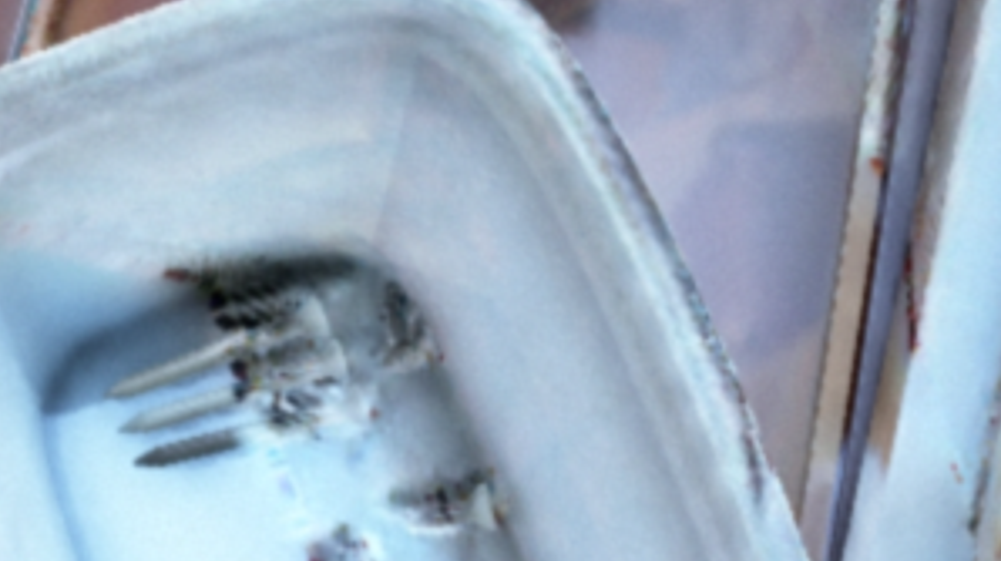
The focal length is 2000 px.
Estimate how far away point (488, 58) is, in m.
0.237
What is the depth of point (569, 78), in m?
0.229
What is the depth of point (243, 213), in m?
0.282
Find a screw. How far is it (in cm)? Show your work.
Location: (156, 458)
Endpoints: (166, 466), (362, 404)
Apparent size = sqrt((362 - 166)^2 + (466 - 404)^2) = 206 px
Physical size: about 3.0 cm
Depth = focal length * physical size / apparent size = 2000 * 3.0 / 206 = 29.1 cm
